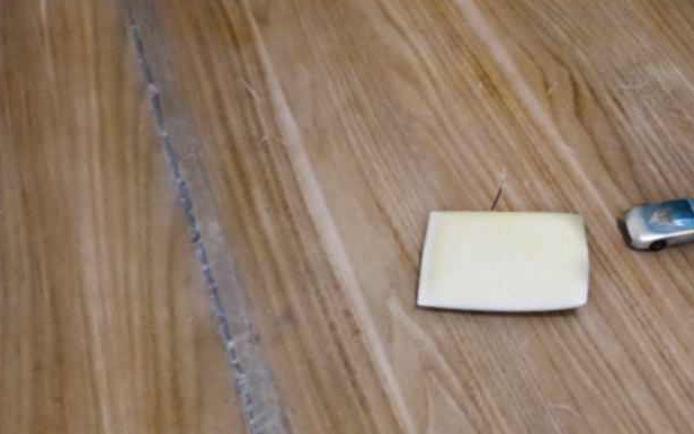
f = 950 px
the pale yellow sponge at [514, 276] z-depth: 59 centimeters
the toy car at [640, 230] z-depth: 60 centimeters
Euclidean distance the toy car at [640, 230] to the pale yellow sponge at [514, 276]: 9 centimeters
